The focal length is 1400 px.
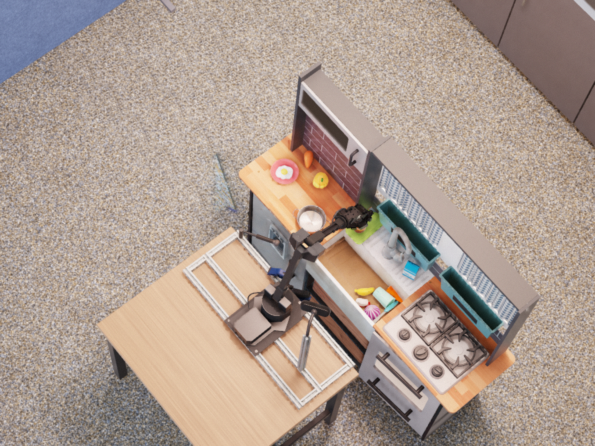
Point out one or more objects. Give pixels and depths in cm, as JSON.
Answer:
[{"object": "microwave door", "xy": [344, 137], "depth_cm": 433.1}, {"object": "tap spout", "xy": [404, 236], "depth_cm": 442.9}, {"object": "silver metal pot", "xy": [311, 213], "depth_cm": 469.6}, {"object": "pink plate", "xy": [296, 172], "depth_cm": 474.3}]

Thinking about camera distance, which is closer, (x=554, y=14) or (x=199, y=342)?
(x=199, y=342)

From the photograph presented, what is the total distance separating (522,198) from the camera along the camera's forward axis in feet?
17.553

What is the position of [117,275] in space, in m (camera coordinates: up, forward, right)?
(-0.194, 5.136, -0.664)

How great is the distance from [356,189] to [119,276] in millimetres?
1033

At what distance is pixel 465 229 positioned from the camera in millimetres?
4135

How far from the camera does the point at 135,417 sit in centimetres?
493.4

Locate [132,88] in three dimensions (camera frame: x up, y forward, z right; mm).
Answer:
(524, 5438, -644)

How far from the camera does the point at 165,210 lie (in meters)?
5.247

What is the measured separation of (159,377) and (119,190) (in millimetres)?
1052

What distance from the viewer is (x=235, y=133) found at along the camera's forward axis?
5.389 m

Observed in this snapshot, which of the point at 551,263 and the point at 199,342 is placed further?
the point at 551,263

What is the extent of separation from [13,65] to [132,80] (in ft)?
1.507

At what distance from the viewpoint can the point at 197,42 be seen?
5.534m

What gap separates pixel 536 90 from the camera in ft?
18.165

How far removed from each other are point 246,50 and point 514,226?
126.2 centimetres

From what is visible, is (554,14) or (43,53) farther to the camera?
(43,53)

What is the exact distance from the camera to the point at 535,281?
5.220 meters
